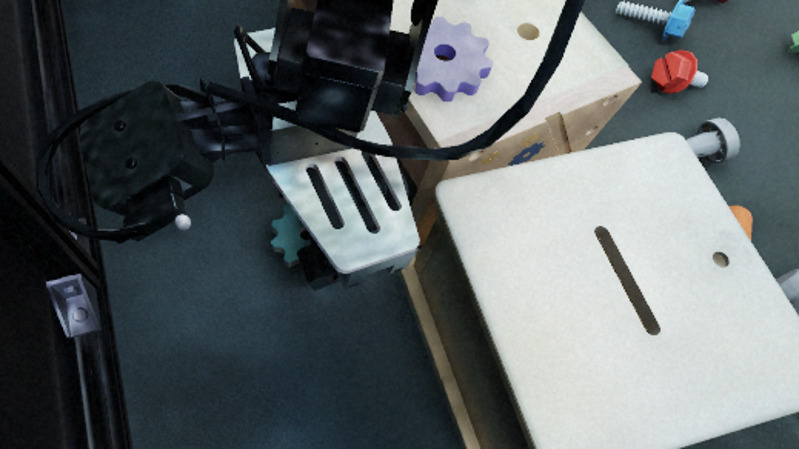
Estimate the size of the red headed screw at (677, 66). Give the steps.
Physical span ≈ 3.0 cm
Edges: (674, 52), (682, 89)
Span in the image = √((682 - 674)² + (89 - 52)²) = 38 px
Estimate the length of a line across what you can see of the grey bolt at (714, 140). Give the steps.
Physical span ≈ 3.6 cm
Edges: (703, 123), (727, 161)
Span in the image = √((727 - 703)² + (161 - 123)²) = 45 px
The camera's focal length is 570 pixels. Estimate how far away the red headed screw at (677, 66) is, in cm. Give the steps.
Depth = focal length × physical span / span in the image = 570 × 3.0 / 38 = 45.0 cm
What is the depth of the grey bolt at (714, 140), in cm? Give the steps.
Depth = focal length × physical span / span in the image = 570 × 3.6 / 45 = 45.6 cm
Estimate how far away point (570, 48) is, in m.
0.325
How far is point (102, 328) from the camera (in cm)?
35.4
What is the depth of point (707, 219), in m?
0.295
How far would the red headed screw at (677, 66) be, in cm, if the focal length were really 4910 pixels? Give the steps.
Depth = focal length × physical span / span in the image = 4910 × 3.0 / 38 = 387.6 cm
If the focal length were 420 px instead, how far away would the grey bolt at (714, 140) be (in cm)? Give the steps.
Depth = focal length × physical span / span in the image = 420 × 3.6 / 45 = 33.6 cm
